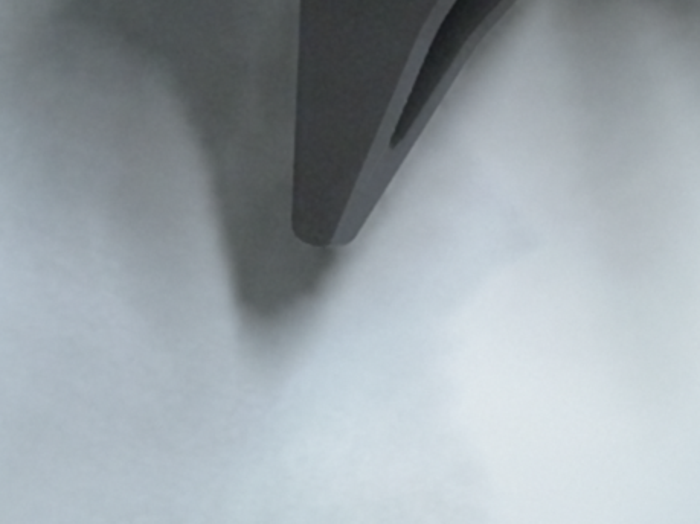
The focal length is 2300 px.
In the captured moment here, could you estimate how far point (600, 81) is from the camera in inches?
13.60

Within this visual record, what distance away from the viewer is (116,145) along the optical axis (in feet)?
1.08

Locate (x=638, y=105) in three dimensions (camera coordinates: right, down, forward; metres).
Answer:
(0.043, -0.023, 0.344)

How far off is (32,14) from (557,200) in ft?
0.27

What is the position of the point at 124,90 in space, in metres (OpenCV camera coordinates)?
(-0.033, -0.025, 0.336)

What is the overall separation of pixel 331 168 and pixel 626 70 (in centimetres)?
8.1

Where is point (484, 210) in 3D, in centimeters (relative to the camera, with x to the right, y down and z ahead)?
(1.9, -0.7, 33.0)

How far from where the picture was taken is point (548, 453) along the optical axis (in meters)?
0.31

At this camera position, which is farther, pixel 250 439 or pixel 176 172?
pixel 176 172

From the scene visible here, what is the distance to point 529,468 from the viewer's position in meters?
0.30

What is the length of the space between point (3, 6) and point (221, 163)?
4.3 cm

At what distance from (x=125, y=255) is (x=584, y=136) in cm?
7.1

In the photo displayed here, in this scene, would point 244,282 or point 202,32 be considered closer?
point 244,282

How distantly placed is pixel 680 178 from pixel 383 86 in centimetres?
7.6

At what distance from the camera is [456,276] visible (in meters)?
0.32

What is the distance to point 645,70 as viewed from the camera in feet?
1.14

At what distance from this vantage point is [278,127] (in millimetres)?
335

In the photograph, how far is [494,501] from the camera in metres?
0.30

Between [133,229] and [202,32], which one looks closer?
[133,229]

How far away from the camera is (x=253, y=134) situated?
1.095ft

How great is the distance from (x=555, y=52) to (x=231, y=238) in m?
0.06
